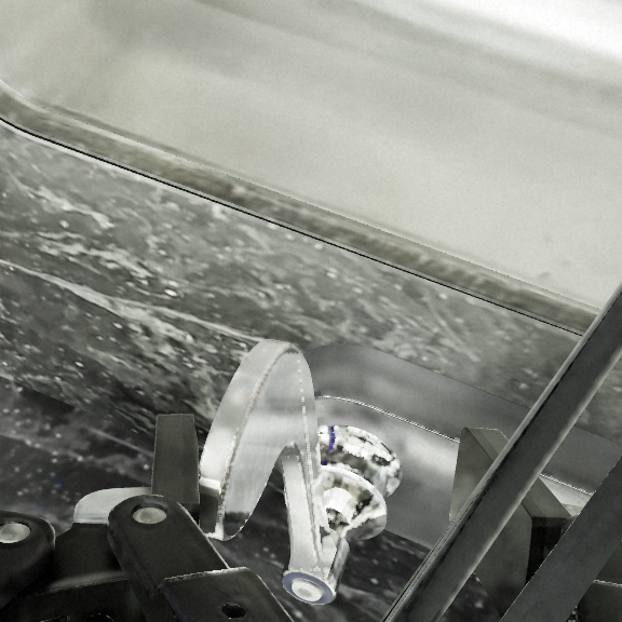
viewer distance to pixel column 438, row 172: 10.5 inches
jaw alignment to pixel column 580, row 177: right: 3.8 inches; up: 1.6 inches
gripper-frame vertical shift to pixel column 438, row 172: up: 1.7 inches
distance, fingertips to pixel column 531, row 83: 7.8 inches
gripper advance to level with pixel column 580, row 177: 4.6 inches
